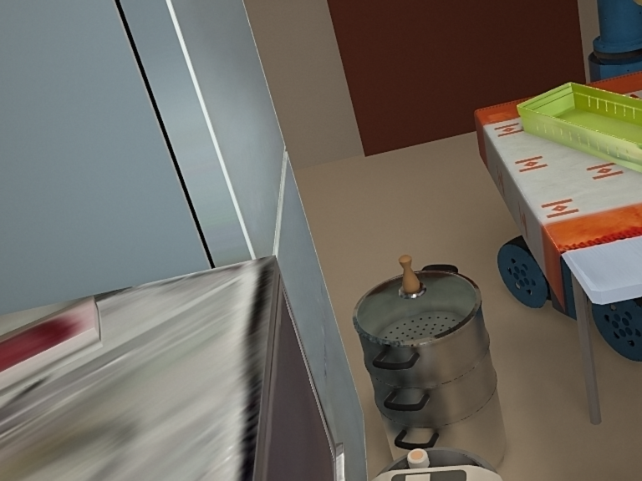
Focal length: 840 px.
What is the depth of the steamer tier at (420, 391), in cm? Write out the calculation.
Real size ≈ 24.8 cm
Endpoints: (376, 401), (495, 375)
Size in the image = √((495 − 376)² + (401 − 375)²) = 122 px
Depth = focal length × real size / size in the image = 840 × 24.8 / 122 = 170.8 cm
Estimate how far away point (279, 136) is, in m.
1.60
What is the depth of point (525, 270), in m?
2.15
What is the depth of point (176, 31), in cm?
97.3
